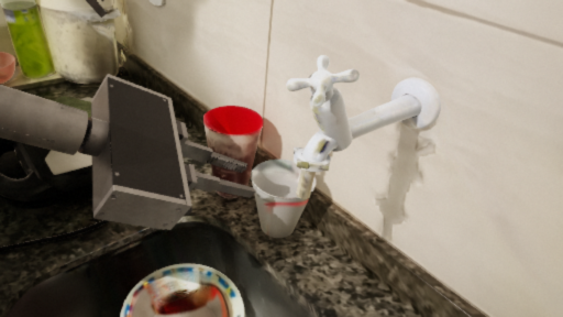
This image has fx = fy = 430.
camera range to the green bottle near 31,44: 91.6 cm
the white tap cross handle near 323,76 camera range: 33.6 cm
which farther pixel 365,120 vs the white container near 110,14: The white container near 110,14
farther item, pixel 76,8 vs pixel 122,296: Pixel 76,8
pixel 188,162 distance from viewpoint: 76.6 cm
